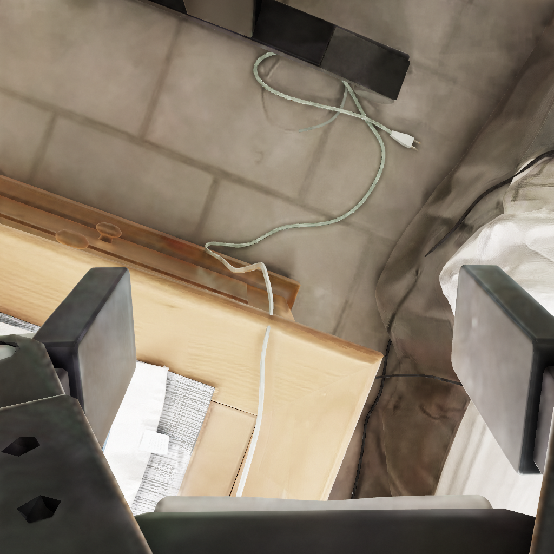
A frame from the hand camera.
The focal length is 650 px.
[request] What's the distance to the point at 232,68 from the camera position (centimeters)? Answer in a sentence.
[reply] The point at 232,68 has a depth from the camera of 113.8cm.
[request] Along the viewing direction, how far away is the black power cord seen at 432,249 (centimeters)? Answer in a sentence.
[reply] From where the picture was taken, the black power cord seen at 432,249 is about 103.2cm away.
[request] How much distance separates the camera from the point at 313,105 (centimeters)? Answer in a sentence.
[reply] Relative to the camera, the point at 313,105 sits at a depth of 111.5cm.
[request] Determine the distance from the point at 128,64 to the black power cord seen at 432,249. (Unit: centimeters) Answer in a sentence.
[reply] From the point at 128,64 to the black power cord seen at 432,249 it is 60.5cm.
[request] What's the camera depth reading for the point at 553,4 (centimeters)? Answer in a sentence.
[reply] Looking through the camera, the point at 553,4 is about 115.5cm away.
